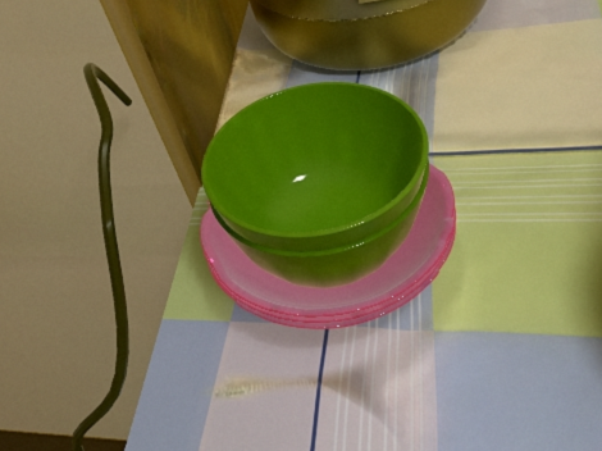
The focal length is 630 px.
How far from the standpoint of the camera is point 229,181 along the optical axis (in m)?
0.459

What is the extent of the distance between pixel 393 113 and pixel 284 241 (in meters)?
0.134

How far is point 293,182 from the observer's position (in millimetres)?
496

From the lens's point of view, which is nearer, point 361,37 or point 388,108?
point 388,108

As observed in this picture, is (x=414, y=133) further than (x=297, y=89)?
No

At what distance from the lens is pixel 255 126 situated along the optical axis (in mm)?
472

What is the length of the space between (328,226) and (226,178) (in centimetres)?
8.3

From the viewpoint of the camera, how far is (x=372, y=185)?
0.480m

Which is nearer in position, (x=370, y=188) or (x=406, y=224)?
(x=406, y=224)

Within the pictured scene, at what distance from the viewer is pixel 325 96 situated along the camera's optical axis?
1.546 ft

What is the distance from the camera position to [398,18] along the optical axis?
1.885 feet

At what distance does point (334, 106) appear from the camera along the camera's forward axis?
0.475 metres

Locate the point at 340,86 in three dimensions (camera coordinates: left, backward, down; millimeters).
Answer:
(-28, -463, -102)

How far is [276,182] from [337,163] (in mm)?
50

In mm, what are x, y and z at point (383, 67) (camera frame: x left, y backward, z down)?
(-81, -631, -157)

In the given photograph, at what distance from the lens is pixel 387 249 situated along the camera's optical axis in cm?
40.6

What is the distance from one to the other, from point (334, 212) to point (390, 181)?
0.046 m
